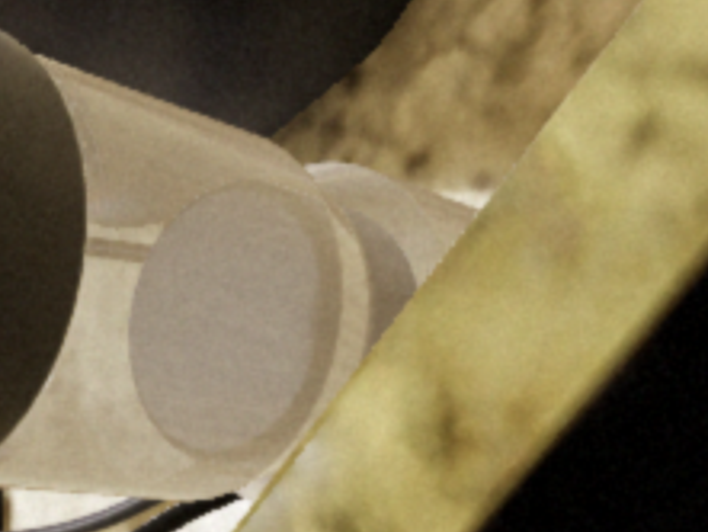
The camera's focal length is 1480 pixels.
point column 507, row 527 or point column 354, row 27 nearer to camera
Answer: point column 507, row 527
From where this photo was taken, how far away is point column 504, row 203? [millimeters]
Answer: 132 mm
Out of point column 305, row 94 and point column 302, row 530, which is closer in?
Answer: point column 302, row 530
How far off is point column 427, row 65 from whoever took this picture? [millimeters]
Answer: 275 mm
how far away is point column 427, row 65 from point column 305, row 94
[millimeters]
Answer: 26 mm
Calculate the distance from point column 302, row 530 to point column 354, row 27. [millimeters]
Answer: 152 mm
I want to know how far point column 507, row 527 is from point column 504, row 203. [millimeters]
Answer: 29 mm
